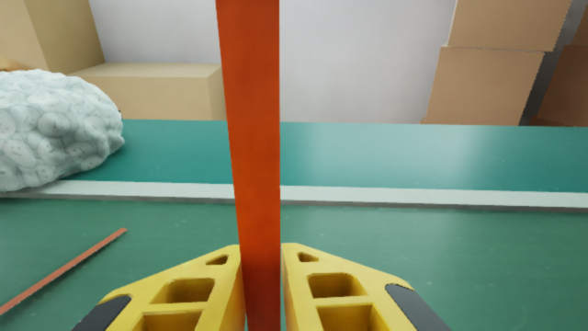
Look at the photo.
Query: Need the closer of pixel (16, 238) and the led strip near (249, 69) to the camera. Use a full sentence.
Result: Of the led strip near (249, 69) and pixel (16, 238), the one nearer the lens is the led strip near (249, 69).
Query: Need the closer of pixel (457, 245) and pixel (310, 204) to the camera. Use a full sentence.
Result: Of pixel (310, 204) and pixel (457, 245), the one nearer the lens is pixel (457, 245).
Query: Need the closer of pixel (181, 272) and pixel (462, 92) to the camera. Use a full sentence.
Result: Of pixel (462, 92) and pixel (181, 272), the one nearer the lens is pixel (181, 272).
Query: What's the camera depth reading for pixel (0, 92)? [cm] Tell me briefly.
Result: The camera's distance to pixel (0, 92) comes out to 44.8 centimeters.
